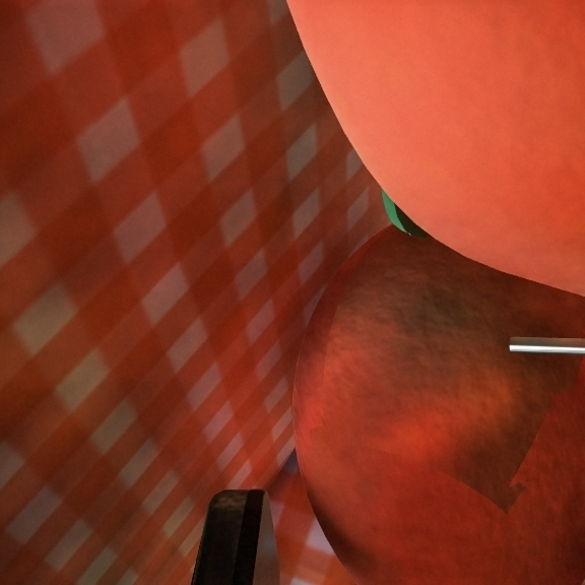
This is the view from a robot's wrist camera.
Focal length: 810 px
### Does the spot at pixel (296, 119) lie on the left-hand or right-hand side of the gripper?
Left

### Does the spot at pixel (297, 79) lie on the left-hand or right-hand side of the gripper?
Left

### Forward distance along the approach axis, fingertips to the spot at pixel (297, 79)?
1.1 cm

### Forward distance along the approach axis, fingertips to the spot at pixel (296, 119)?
1.1 cm

